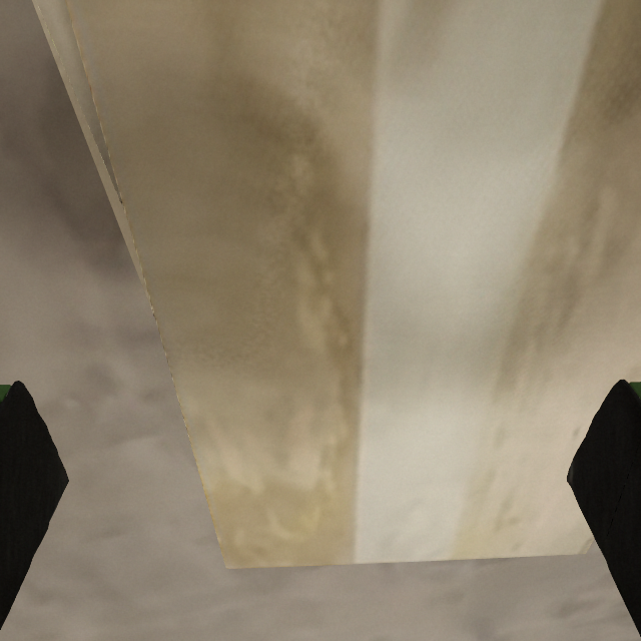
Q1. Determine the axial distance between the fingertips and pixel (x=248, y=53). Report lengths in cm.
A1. 10.2

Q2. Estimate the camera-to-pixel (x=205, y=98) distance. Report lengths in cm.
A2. 16.0

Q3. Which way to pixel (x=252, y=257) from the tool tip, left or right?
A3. left

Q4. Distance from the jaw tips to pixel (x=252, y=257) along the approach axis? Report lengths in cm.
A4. 10.2

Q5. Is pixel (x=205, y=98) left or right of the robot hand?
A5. left

